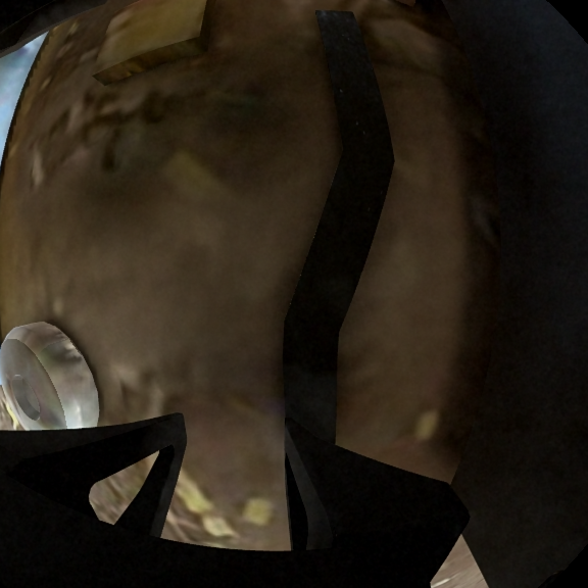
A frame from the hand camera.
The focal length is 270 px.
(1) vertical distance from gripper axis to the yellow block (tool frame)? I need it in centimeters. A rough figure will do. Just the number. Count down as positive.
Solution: -20
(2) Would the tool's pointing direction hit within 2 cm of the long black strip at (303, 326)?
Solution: No
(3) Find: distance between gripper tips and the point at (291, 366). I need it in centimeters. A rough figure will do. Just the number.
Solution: 3
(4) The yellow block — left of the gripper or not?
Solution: Yes
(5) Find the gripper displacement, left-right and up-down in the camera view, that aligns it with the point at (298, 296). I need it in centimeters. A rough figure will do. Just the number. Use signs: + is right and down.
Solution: 2, -5
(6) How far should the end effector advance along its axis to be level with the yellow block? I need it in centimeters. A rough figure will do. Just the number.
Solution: 1
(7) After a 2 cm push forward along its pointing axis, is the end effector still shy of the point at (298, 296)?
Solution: No
